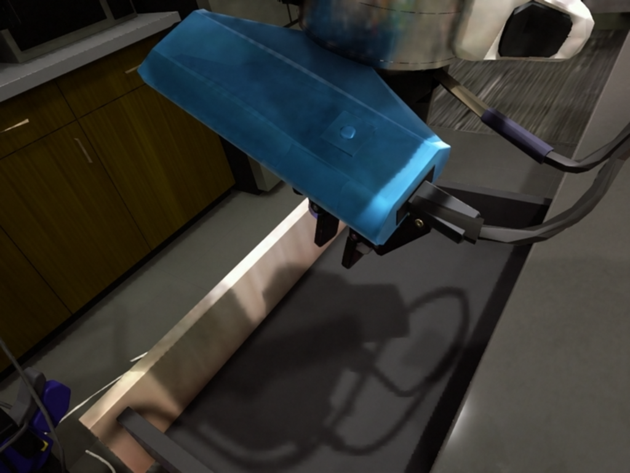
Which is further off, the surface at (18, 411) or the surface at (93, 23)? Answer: The surface at (93, 23)
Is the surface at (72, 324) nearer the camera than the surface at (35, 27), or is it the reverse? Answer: The surface at (35, 27)
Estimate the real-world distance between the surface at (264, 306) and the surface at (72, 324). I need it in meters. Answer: 1.58 m
